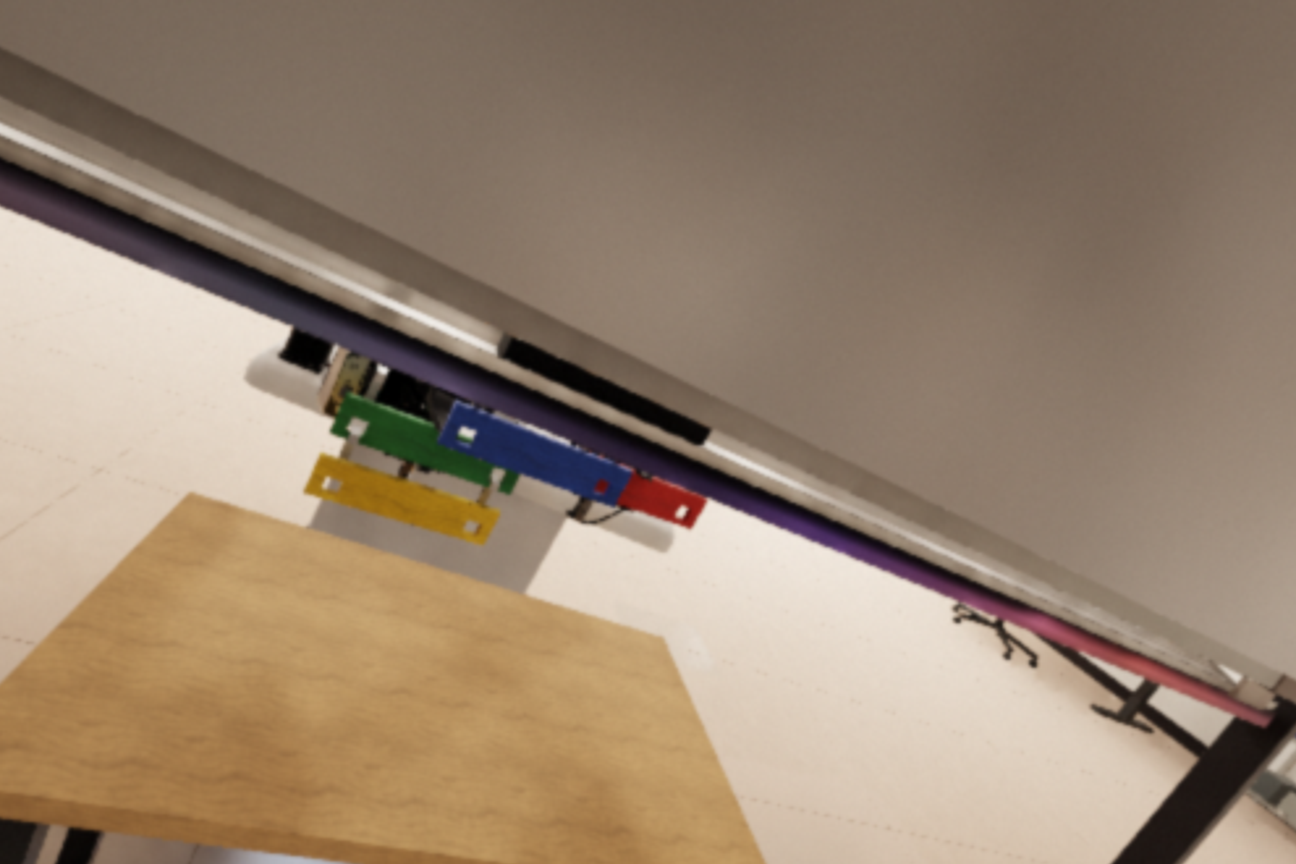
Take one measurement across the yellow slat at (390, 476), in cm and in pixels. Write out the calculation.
True size ≈ 15.8 cm
Endpoints: (319, 456), (499, 509)
Size in the image = √((499 - 319)² + (509 - 456)²) = 188 px
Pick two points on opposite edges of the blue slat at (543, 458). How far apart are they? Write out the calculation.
True size ≈ 15.8 cm
Endpoints: (448, 420), (623, 490)
Size in the image = √((623 - 448)² + (490 - 420)²) = 188 px
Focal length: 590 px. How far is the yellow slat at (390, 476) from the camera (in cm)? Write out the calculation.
Depth = focal length × true size / size in the image = 590 × 15.8 / 188 = 49.6 cm
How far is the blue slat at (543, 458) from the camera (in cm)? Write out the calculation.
Depth = focal length × true size / size in the image = 590 × 15.8 / 188 = 49.6 cm
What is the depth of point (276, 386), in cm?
79.4
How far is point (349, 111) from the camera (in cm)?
29.1
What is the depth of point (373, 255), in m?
0.309
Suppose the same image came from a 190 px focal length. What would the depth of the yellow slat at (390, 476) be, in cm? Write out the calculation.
Depth = focal length × true size / size in the image = 190 × 15.8 / 188 = 16.0 cm
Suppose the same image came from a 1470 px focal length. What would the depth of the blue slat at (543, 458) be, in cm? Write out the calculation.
Depth = focal length × true size / size in the image = 1470 × 15.8 / 188 = 123.5 cm
